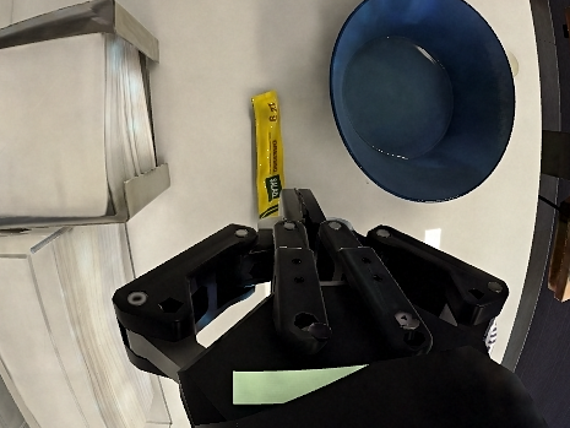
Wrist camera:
Operator: How far must the arm move sideways so the gripper is aligned with the yellow packet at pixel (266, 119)?
Robot: Looks like 0.5 centimeters left.
Operator: Advance the TCP 30 centimeters along its approach direction: would it remain short of the dark blue bowl at pixel (399, 50)? Yes or no?
Robot: No.
Operator: How far must the arm move sideways so the gripper is aligned with the dark blue bowl at pixel (399, 50)?
Robot: 12.0 centimeters right, approximately.
